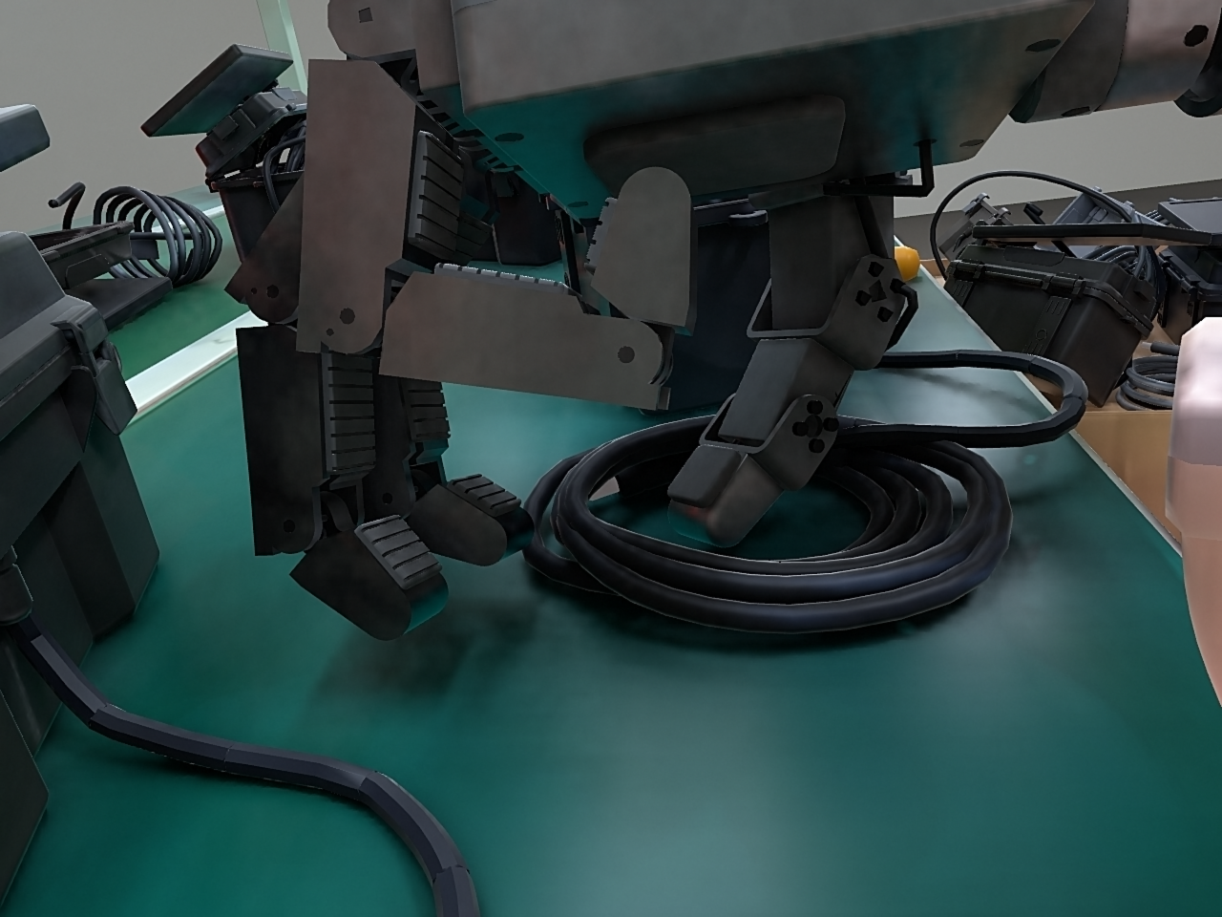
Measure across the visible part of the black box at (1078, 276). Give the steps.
True size ≈ 15.9 cm
Edges: (994, 225), (1150, 319)
Apparent size = sqrt((1150 - 994)^2 + (319 - 225)^2) = 182 px
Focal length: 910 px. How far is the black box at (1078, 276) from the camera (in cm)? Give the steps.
Depth = focal length * true size / apparent size = 910 * 15.9 / 182 = 79.5 cm
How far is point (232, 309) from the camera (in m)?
0.69
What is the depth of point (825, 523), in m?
0.26
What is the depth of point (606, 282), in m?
0.16
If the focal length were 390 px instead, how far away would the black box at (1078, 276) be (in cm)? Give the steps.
Depth = focal length * true size / apparent size = 390 * 15.9 / 182 = 34.1 cm
